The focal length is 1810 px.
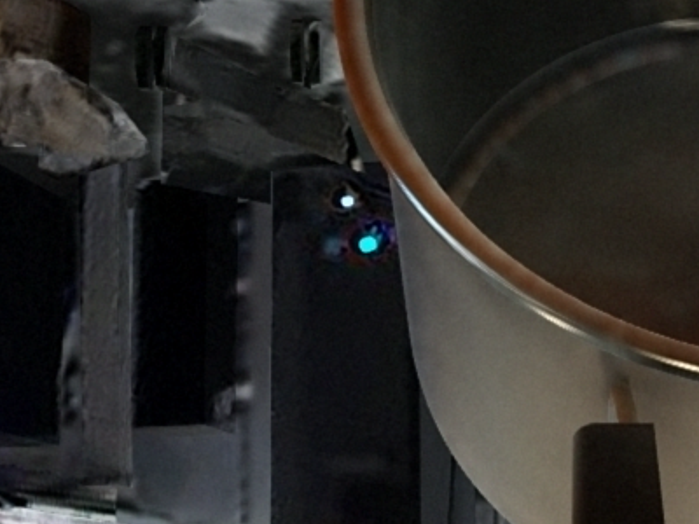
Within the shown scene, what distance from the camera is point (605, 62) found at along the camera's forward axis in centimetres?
26.0

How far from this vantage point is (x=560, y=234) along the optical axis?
24.6 centimetres

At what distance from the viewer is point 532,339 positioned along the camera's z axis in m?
0.178

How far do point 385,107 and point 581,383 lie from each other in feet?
0.109

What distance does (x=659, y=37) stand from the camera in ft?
0.855

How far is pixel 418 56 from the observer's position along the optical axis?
223 mm

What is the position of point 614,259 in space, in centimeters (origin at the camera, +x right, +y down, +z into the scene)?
(3.6, 0.0, 24.3)

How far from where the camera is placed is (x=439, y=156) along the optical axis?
245mm

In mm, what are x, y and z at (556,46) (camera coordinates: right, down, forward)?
(29, -30, 255)

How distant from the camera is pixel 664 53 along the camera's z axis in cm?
26.1

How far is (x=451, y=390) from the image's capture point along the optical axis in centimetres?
21.1

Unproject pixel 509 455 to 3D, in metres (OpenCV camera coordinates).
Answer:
(0.018, 0.022, 0.206)

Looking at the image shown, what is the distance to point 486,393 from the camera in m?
0.199
